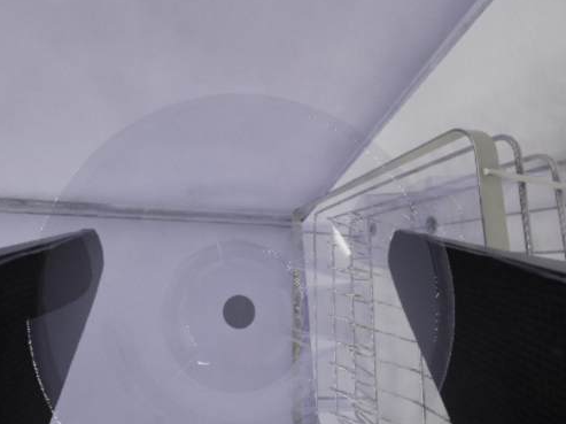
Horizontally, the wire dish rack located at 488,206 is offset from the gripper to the right.
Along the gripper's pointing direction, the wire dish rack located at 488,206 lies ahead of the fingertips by 8.0 centimeters.
